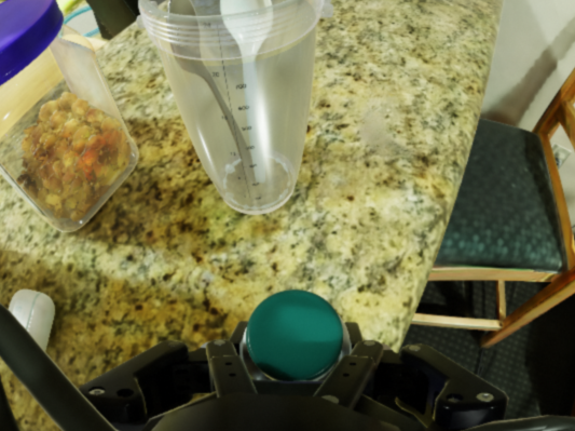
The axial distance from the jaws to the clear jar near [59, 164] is 4 centimeters.
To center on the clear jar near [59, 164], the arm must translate left.
